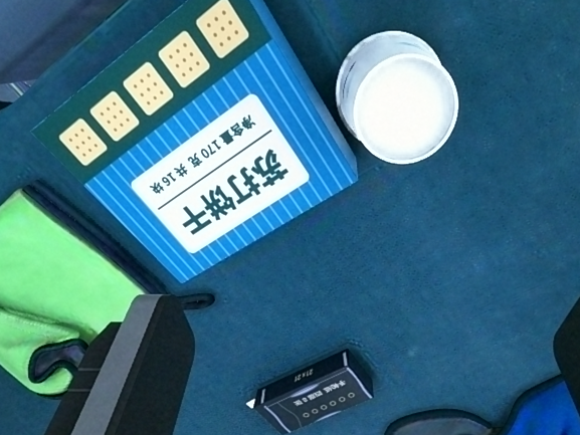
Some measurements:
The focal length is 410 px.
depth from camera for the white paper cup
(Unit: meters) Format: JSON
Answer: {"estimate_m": 0.208}
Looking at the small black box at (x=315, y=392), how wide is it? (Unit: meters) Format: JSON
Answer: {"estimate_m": 0.056}
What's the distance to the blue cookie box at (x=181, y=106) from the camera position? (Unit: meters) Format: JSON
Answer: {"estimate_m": 0.247}
